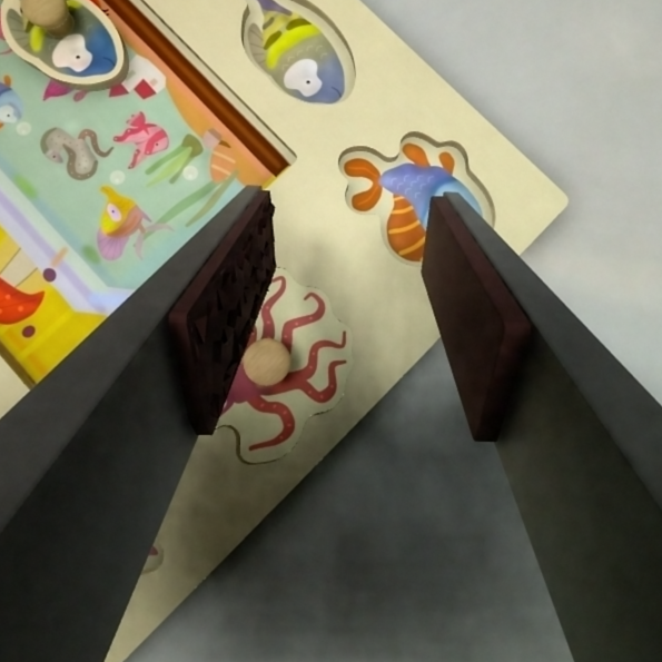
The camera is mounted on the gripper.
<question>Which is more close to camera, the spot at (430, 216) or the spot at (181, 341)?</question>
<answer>Should be the spot at (181, 341).</answer>
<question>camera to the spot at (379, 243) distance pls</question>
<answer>Estimated at 5.1in.</answer>
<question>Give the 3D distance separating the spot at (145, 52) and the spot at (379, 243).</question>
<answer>My estimate is 4.2in.</answer>
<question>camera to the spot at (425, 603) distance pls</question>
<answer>That's 5.0in.</answer>
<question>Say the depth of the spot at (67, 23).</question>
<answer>5.5in.</answer>
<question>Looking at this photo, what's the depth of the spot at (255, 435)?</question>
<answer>That's 5.0in.</answer>
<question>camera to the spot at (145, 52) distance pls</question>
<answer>Roughly 5.7in.</answer>
